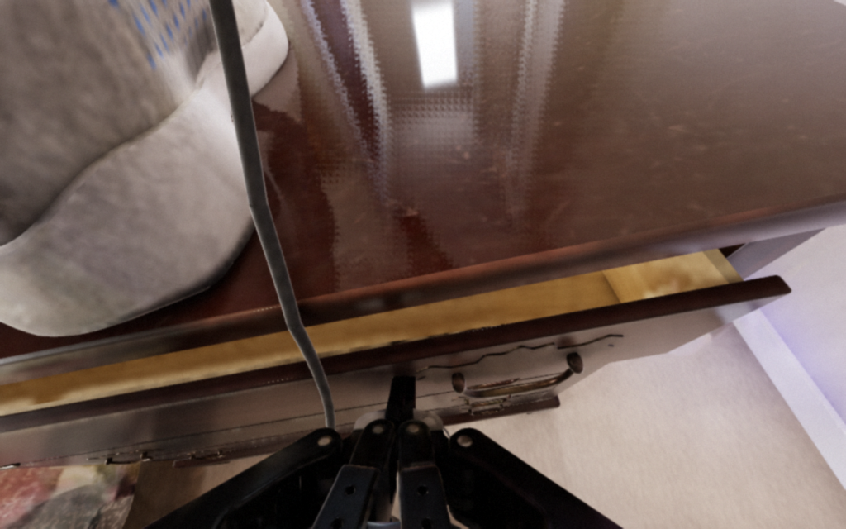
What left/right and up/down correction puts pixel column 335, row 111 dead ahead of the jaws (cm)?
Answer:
left: 3.5 cm; up: 14.5 cm
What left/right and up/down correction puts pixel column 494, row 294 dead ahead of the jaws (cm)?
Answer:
right: 6.6 cm; up: 3.4 cm
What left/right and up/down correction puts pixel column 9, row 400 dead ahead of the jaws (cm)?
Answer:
left: 34.4 cm; down: 6.1 cm
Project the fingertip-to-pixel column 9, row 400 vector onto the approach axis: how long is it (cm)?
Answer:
9.0 cm
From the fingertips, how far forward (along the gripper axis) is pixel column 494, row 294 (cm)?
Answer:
8.2 cm
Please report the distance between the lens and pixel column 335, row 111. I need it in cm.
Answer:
15.1 cm
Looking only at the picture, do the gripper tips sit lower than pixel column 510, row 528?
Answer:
no
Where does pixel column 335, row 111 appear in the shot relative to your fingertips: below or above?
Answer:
above
